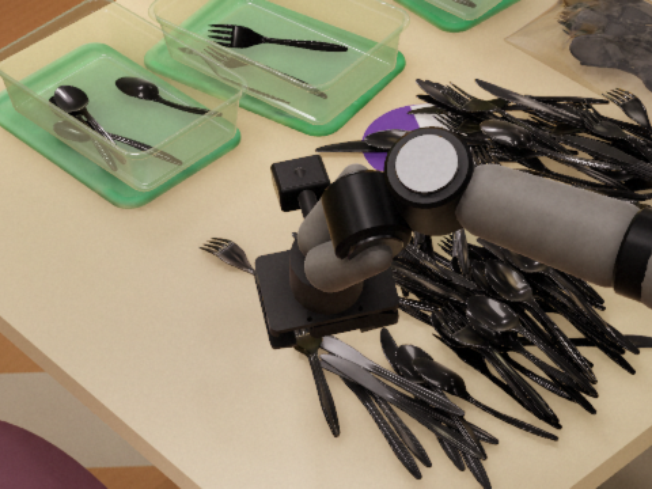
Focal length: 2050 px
Prompt: Looking at this photo, what's the depth of the spot at pixel (368,390)?
Response: 5.6 ft

Prompt: Looking at this photo, what's the depth of the clear tray at (103,44)?
Response: 6.8 ft

Prompt: Looking at this photo, what's the depth of the spot at pixel (466,148)?
Response: 4.8 ft

Prompt: Looking at this photo, what's the depth of the spot at pixel (322,151)?
Response: 6.4 ft

Prompt: Looking at this photo, what's the depth of the green lid at (6,117)?
Response: 6.6 ft

Prompt: Looking at this photo, what's the depth of the spot at pixel (485,174)?
Response: 4.7 ft

